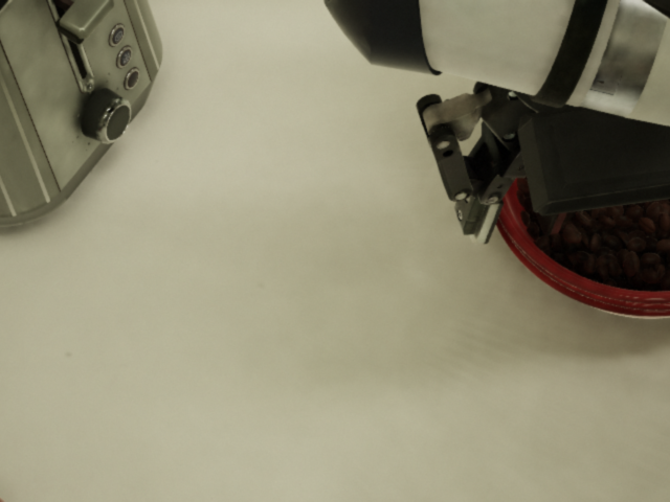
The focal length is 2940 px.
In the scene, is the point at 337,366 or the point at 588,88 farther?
the point at 337,366

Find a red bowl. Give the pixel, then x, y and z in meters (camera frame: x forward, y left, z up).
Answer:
(509,214), at (1.435, -0.085, 0.018)

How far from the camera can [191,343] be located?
1490 millimetres

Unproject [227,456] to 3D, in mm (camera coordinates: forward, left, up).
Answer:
(1457, 53, -102)

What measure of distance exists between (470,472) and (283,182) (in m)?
0.20

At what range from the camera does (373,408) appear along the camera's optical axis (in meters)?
1.47

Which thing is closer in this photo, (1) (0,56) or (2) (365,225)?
(1) (0,56)

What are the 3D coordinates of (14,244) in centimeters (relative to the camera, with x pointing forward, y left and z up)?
(152.7, 16.7, 0.4)

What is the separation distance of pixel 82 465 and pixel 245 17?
278 millimetres

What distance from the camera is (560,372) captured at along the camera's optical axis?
146.8 centimetres

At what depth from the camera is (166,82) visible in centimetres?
157.2

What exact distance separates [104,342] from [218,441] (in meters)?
0.08

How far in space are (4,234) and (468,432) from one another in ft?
0.88

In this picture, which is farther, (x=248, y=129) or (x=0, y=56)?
(x=248, y=129)

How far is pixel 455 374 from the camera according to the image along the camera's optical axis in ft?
4.83

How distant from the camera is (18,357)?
1493mm

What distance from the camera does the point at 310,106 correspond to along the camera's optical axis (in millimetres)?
1559

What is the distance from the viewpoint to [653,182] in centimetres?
125.2
